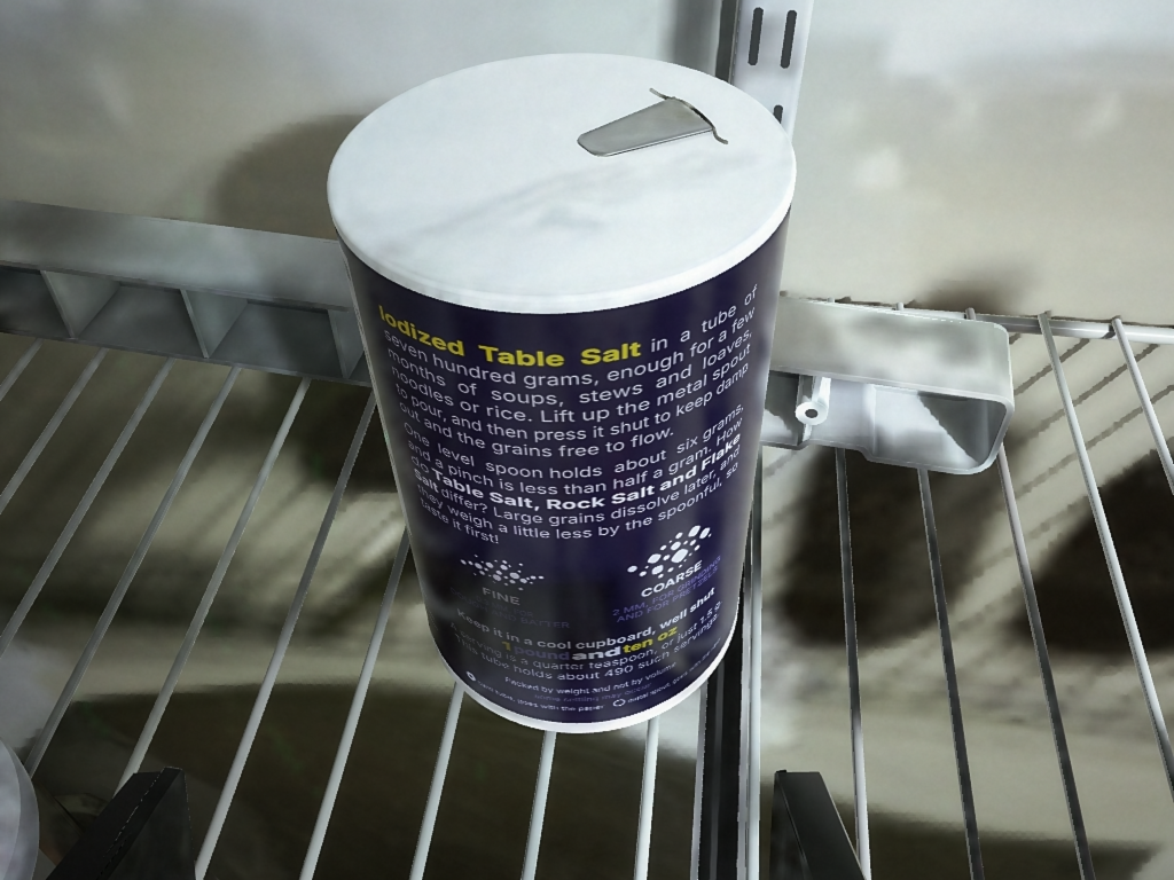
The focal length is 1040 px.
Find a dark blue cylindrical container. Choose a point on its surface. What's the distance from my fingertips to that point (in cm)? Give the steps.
Where the fingertips would meet: pixel (487, 795), depth ≈ 14.9 cm
Dark blue cylindrical container: pixel (597, 576), depth ≈ 21.1 cm
Ahead = object depth - fingertip depth = 21.1 - 14.9 = 6.2 cm
Right of the fingertips ≈ 1.7 cm
Down from the fingertips ≈ -2.3 cm
Straight-line distance = √(ahead² + right² + down²) = √(6.2² + 1.7² + (-2.3)²) = 6.8 cm
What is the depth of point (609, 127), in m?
0.196
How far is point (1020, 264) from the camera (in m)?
0.391
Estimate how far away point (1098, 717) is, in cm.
61.2
